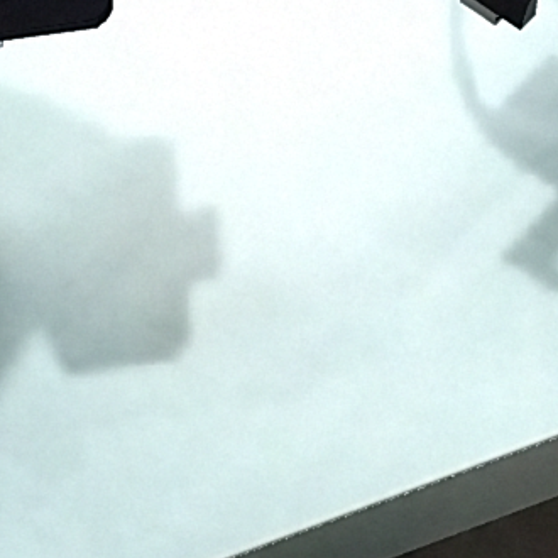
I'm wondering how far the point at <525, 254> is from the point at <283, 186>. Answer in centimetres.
About 6.1 centimeters, straight-line.

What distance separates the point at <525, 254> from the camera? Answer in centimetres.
The depth is 83.0 centimeters.

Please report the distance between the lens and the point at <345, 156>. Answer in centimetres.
Estimated at 85.2 centimeters.

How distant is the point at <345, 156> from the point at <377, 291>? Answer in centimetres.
Somewhere around 4.0 centimeters.

